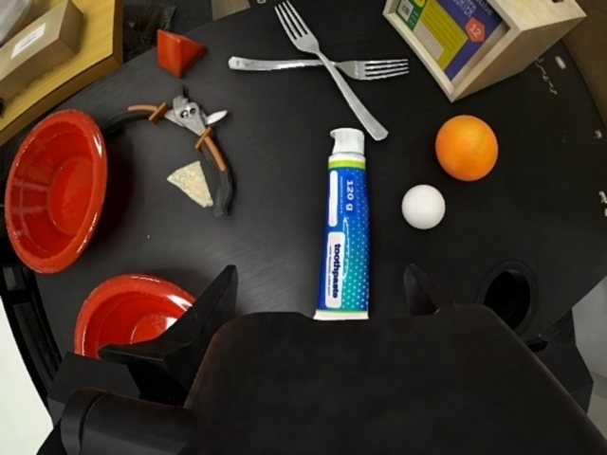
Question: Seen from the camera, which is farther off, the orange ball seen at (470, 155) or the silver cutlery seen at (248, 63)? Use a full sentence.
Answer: Of the pair the orange ball seen at (470, 155) and the silver cutlery seen at (248, 63), the one farther out is the silver cutlery.

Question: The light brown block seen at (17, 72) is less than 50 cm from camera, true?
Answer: yes

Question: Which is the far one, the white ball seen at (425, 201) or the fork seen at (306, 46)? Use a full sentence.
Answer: When the white ball seen at (425, 201) and the fork seen at (306, 46) are compared by camera distance, the farther is the fork.

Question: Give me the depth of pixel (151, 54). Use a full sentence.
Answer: From the viewpoint of this photo, pixel (151, 54) is 29.5 cm away.

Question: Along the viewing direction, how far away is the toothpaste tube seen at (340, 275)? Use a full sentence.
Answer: The range from the camera to the toothpaste tube seen at (340, 275) is 25.0 cm.

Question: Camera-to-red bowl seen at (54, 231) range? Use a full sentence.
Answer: The camera sees the red bowl seen at (54, 231) at a depth of 27.3 cm.

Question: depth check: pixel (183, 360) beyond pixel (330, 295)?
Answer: no

